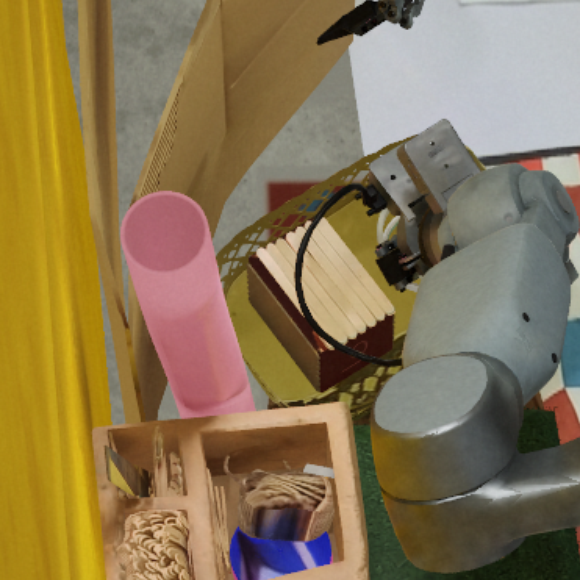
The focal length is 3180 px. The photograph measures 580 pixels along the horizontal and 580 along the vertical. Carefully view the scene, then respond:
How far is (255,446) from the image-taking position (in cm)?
244.4

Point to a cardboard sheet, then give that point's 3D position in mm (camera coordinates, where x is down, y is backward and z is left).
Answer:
(102, 194), at (-76, -2554, 150)

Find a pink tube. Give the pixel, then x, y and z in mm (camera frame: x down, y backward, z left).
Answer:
[172,263], at (-19, -2284, 84)

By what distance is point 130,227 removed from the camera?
2.161 m

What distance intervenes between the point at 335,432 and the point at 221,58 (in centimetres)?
43.0

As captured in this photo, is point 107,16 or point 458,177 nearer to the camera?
point 458,177

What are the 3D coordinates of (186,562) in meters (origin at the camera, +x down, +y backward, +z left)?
(0.202, -2.363, 0.077)

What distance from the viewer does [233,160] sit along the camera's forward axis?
2.884 meters

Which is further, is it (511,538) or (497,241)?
(497,241)

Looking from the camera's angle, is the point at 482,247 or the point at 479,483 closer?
the point at 479,483

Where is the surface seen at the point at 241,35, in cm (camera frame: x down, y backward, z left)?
(-21.8, -272.3, 4.1)

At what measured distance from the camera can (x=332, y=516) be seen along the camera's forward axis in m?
2.442

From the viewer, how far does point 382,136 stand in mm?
2956

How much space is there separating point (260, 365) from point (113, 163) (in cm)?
29.7

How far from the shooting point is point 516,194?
2.337 meters

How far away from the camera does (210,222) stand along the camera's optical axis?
2870 mm

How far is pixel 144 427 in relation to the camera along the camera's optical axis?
2.421 m

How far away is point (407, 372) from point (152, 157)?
1.707 ft

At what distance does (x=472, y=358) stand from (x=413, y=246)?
441 millimetres
